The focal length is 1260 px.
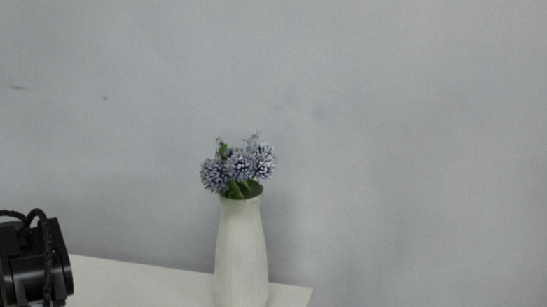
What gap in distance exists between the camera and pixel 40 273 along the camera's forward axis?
1696mm

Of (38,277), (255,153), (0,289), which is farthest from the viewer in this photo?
(255,153)

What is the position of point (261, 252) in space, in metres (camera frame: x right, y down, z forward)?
(-0.021, 0.171, 2.190)

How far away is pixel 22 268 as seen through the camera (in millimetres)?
1694

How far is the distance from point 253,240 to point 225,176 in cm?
14.4

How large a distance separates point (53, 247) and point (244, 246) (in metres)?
0.50

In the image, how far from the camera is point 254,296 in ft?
7.24

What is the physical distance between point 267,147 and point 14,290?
1.952 feet

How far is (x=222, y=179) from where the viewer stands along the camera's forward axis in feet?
6.84

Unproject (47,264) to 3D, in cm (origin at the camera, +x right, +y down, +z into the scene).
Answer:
(-30.0, 14.8, 168.0)

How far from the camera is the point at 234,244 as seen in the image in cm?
216.4

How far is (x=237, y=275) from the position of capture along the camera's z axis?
2.18 meters

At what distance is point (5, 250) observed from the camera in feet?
5.63

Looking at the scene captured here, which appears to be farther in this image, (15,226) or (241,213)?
(241,213)

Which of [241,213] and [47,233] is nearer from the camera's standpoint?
[47,233]

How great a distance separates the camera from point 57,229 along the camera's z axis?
1757 millimetres

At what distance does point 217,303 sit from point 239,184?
27.8 centimetres

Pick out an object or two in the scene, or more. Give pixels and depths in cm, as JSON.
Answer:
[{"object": "white vase", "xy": [238, 294], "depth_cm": 219.8}]
